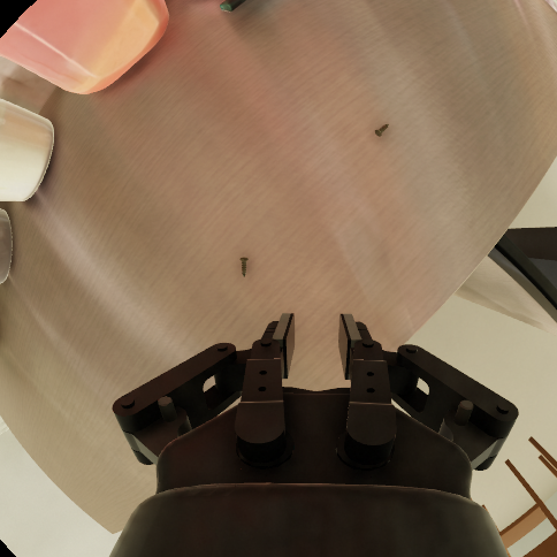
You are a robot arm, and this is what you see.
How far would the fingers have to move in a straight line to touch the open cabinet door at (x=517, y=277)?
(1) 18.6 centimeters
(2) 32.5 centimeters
(2) 32.5 centimeters
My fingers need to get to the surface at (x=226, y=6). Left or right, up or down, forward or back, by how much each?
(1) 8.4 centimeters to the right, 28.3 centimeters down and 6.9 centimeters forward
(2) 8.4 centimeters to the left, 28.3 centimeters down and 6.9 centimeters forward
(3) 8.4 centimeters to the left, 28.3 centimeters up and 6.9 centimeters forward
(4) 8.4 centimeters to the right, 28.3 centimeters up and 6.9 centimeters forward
(3) 8.4 centimeters to the left, 28.3 centimeters up and 6.9 centimeters forward
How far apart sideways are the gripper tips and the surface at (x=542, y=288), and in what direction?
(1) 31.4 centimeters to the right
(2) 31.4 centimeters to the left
(1) 31.4 centimeters to the right
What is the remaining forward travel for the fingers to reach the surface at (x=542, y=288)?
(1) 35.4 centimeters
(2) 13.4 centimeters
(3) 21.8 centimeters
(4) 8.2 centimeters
(2) 13.4 centimeters
